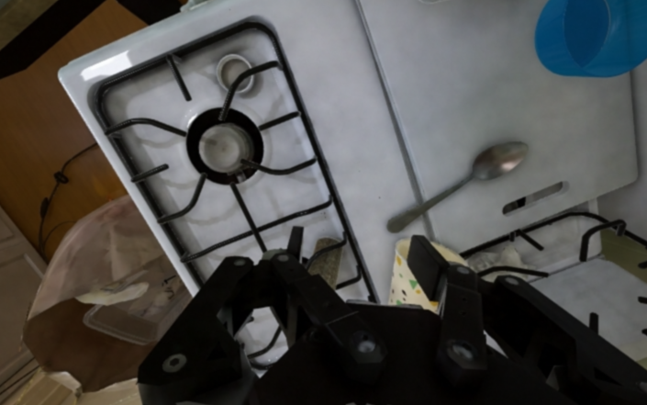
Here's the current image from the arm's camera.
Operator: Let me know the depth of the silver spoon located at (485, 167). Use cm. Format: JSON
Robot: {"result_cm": 34.7}
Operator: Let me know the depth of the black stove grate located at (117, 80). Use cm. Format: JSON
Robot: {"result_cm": 28.9}
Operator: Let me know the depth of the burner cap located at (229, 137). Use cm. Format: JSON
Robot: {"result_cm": 32.5}
